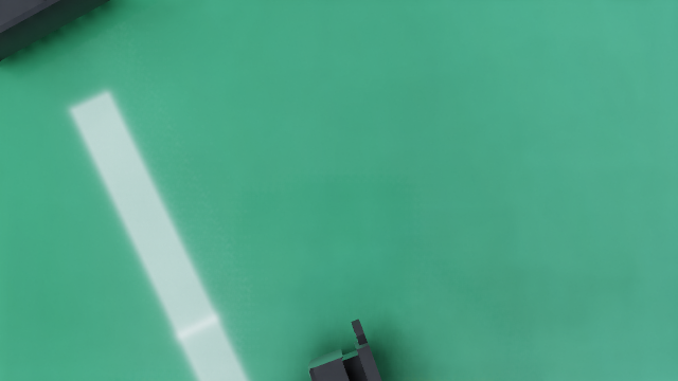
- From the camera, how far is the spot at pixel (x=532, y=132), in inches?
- Approximately 4.6 inches
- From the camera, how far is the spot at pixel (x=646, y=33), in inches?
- Approximately 4.7 inches
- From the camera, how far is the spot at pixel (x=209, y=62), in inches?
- Approximately 4.6 inches
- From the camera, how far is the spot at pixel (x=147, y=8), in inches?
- Approximately 4.6 inches
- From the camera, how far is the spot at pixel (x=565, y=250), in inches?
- Approximately 4.6 inches
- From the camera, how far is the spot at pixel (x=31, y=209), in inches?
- Approximately 4.5 inches
